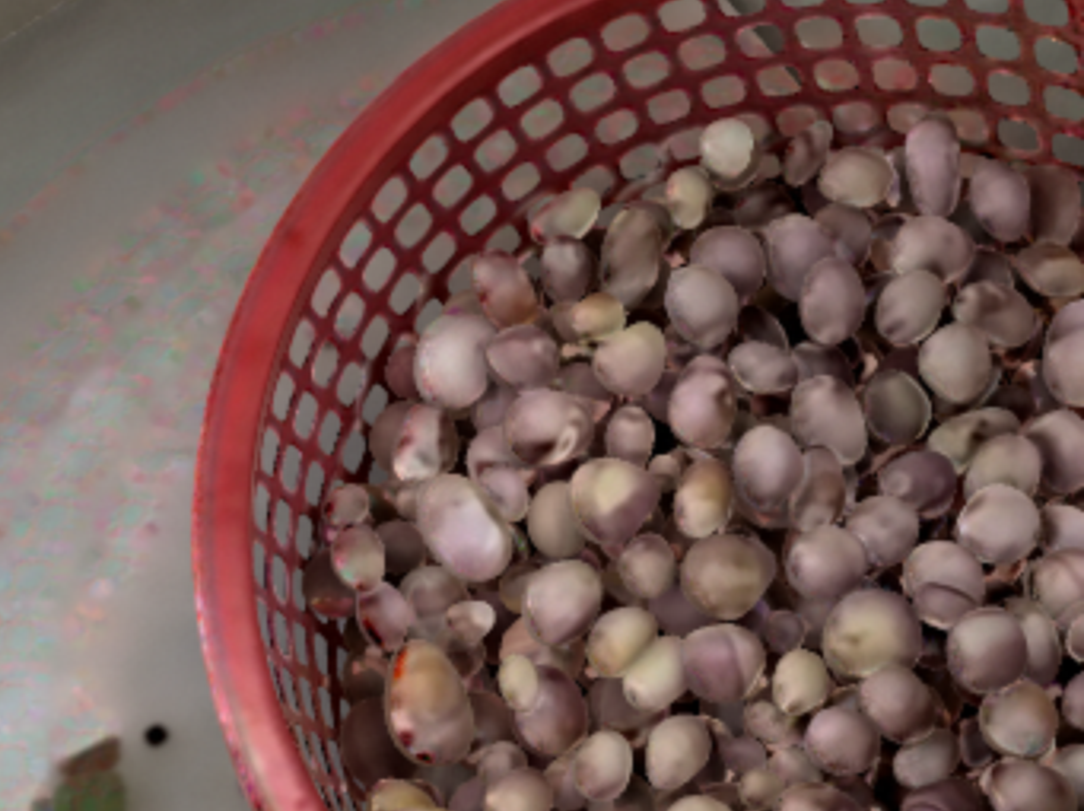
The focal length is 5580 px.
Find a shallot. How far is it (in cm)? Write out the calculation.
Location: (1028, 713)
Endpoints: (982, 736), (1054, 707)
Span in the image = sqrt((1054 - 982)^2 + (736 - 707)^2) = 78 px
True span ≈ 2.1 cm
Depth = focal length * true span / span in the image = 5580 * 2.1 / 78 = 150.2 cm
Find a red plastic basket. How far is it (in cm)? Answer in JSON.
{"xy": [236, 478], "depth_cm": 152.3}
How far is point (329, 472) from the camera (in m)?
1.596
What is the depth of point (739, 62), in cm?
162.7
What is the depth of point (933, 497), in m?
1.565
